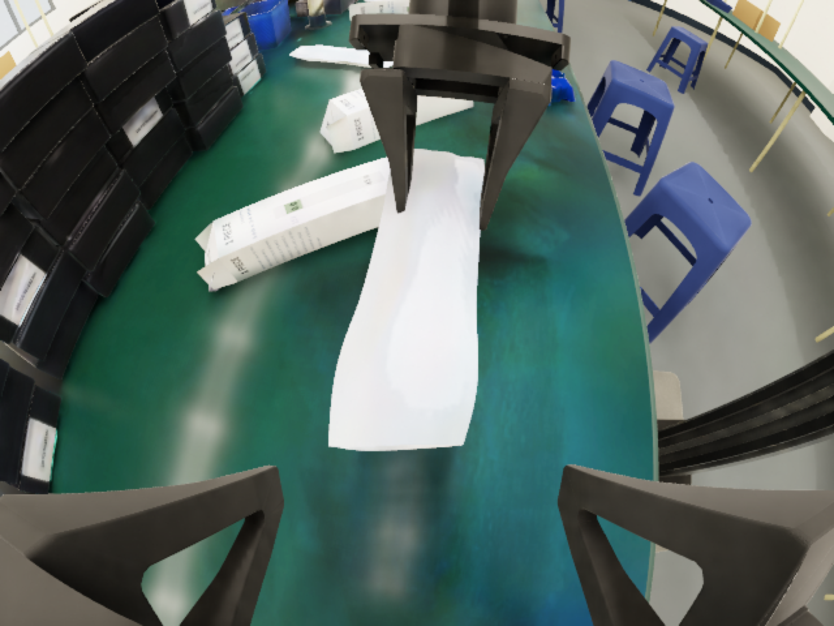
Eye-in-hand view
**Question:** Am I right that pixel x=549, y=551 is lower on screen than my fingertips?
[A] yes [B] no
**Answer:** [A]

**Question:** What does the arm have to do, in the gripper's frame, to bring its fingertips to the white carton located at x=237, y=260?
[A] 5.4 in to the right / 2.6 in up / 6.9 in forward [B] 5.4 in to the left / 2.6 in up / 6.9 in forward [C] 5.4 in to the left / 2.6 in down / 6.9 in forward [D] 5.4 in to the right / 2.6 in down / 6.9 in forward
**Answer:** [B]

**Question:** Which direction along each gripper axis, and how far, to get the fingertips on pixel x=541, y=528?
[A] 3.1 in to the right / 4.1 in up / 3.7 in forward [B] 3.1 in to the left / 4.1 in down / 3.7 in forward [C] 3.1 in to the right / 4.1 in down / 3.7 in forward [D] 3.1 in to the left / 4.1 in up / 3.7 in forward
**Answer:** [C]

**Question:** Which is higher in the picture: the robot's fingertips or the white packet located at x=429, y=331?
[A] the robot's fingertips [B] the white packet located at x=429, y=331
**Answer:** [B]

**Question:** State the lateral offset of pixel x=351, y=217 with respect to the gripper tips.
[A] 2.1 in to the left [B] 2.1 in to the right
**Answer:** [A]

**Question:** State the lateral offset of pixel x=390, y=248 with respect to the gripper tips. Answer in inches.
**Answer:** 0.5 in to the left

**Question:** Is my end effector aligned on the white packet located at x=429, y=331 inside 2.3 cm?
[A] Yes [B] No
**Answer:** [B]

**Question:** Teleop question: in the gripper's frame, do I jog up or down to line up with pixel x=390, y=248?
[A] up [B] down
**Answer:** [A]

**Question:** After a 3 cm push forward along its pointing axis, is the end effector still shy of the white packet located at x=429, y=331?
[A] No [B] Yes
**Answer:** [B]

